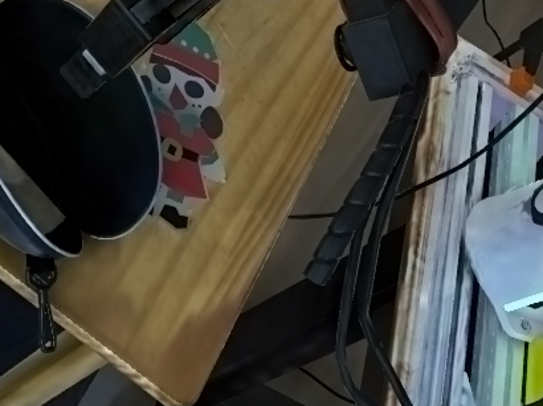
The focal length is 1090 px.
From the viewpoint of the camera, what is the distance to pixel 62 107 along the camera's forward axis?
2.247ft

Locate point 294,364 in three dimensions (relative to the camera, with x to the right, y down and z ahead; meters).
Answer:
(0.029, 0.212, 1.471)

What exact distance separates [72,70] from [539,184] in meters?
0.71

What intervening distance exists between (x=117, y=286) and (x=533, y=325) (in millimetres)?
634

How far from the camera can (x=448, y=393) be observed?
1103 mm

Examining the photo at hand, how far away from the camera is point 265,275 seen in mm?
1953

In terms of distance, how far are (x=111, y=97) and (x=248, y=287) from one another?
6.12 inches

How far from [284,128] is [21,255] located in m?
0.24

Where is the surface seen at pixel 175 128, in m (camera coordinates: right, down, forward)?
(-0.066, -0.051, 0.740)

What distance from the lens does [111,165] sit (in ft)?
2.24

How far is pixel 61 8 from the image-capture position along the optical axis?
667 millimetres

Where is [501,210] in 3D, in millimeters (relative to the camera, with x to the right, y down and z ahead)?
(240, 7, 1170)

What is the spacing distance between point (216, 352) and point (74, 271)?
0.345ft

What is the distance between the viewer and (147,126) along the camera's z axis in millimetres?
669

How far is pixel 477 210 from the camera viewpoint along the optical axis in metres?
1.20

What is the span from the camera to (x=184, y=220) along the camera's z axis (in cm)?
71.6

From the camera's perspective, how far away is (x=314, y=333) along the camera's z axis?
138.9cm
